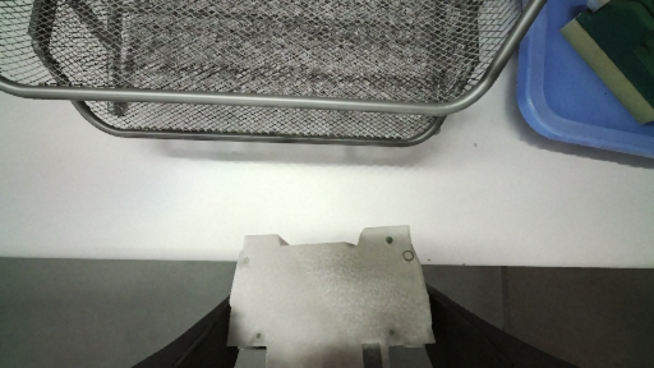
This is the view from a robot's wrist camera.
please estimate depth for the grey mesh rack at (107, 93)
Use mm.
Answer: About 121 mm.
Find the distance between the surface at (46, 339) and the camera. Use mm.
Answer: About 875 mm.
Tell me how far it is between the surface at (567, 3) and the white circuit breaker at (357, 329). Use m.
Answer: About 0.365 m.
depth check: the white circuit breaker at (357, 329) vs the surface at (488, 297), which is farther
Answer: The surface at (488, 297).
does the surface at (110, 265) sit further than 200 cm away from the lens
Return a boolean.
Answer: False
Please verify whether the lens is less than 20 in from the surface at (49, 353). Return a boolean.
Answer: False
